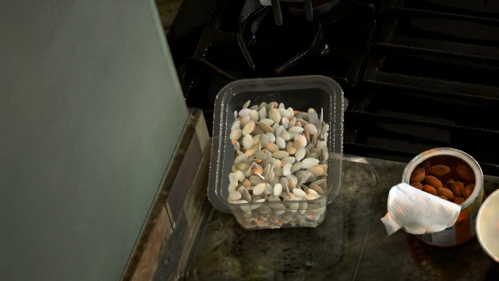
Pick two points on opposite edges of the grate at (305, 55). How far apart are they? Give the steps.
True span ≈ 22.7 cm
Endpoints: (199, 42), (365, 63)
Apparent span = √((365 - 199)² + (63 - 42)²) = 167 px
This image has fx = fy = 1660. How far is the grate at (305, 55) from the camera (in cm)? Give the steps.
Depth = focal length × true span / apparent span = 1660 × 22.7 / 167 = 225.6 cm
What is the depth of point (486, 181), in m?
1.810
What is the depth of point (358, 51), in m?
2.144
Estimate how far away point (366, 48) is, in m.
2.144
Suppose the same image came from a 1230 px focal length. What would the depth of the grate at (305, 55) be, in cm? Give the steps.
Depth = focal length × true span / apparent span = 1230 × 22.7 / 167 = 167.2 cm
